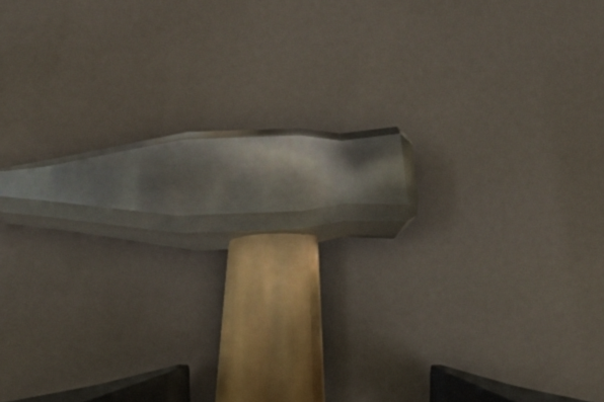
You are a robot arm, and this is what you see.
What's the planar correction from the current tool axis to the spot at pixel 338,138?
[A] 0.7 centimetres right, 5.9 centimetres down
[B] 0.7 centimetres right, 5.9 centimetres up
B
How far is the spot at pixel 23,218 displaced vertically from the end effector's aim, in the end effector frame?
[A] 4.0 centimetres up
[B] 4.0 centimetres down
A
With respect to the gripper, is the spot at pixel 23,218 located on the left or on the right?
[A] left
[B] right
A
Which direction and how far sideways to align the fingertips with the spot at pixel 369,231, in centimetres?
1.5 centimetres right
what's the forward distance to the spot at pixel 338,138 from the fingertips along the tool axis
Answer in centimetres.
0.7 centimetres
